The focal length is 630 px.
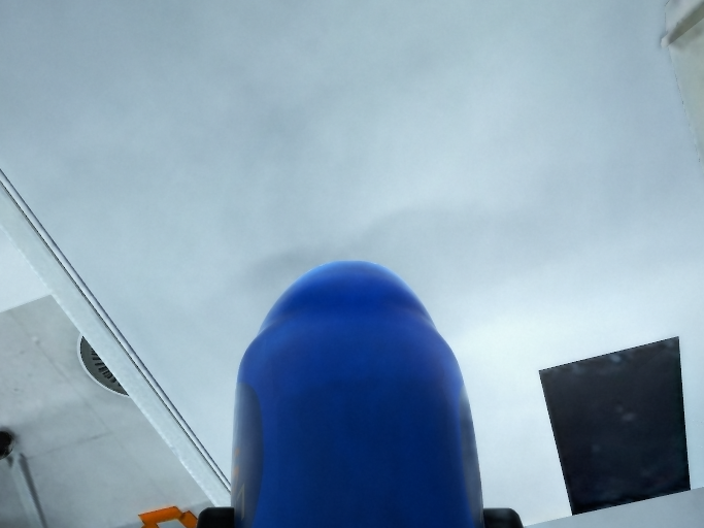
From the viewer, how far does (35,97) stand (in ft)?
0.548

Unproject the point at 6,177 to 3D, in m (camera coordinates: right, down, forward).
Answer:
(-0.101, -0.025, 0.179)

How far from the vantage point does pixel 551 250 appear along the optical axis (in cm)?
20.2

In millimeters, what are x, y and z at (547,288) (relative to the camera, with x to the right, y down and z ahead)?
(64, 8, 210)

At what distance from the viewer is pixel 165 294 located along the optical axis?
8.00 inches

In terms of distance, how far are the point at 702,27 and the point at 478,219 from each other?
75 mm

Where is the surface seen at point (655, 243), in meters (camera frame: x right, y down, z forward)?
(0.095, -0.006, 0.202)

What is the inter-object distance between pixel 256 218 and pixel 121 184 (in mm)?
41

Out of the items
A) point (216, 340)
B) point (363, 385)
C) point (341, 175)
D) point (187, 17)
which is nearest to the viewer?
point (363, 385)

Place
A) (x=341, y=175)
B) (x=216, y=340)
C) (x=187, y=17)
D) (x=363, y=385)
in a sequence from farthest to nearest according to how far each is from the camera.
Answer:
(x=216, y=340) → (x=341, y=175) → (x=187, y=17) → (x=363, y=385)

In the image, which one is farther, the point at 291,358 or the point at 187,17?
the point at 187,17

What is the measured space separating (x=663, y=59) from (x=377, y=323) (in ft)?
0.364

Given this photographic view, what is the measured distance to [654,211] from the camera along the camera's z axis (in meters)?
0.196

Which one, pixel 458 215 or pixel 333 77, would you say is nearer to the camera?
pixel 333 77

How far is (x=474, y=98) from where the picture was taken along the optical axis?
17.4 cm

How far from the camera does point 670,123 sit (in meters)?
0.181

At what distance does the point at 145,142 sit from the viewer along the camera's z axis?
176 millimetres

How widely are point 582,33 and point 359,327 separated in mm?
102

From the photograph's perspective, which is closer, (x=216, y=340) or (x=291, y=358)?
(x=291, y=358)

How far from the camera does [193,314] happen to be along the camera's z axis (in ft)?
0.682

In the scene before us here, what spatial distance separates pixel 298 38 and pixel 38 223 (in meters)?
0.096

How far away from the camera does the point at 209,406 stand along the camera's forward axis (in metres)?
0.230

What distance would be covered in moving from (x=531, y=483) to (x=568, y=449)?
23mm
